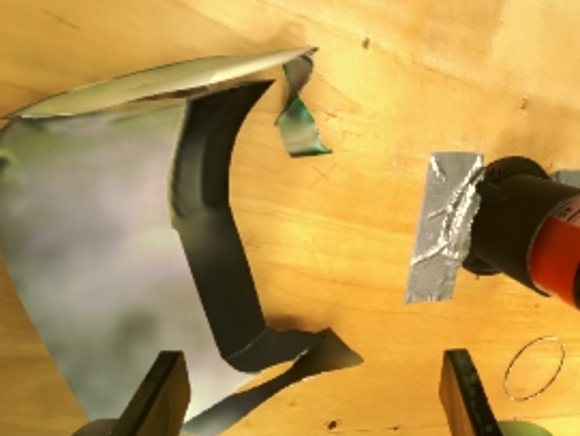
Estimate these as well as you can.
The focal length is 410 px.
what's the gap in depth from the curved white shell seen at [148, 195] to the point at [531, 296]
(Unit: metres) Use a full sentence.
Taking the curved white shell seen at [148, 195] as the reference, the point at [531, 296] is farther away by 0.179 m.

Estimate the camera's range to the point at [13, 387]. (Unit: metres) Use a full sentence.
Relative to the camera, the point at [13, 387] sits at a depth of 0.266 m.

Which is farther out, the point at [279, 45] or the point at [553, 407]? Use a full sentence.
In this photo, of the point at [279, 45] and the point at [553, 407], the more distant one is the point at [553, 407].

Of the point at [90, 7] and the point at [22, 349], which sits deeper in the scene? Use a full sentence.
Out of the point at [90, 7] and the point at [22, 349], the one further from the camera is the point at [22, 349].

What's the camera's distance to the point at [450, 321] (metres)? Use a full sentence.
The distance between the lens and the point at [450, 321] is 0.344 m.

